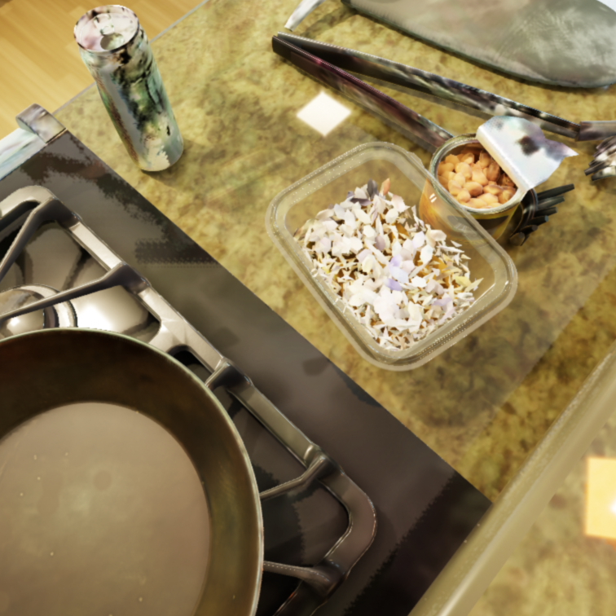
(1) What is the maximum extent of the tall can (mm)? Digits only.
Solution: 153
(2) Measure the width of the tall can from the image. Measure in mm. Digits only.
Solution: 56
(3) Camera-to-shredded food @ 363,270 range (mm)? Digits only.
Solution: 461
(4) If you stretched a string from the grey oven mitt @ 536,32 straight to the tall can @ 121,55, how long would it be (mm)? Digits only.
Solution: 423
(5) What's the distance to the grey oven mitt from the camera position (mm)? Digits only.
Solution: 577
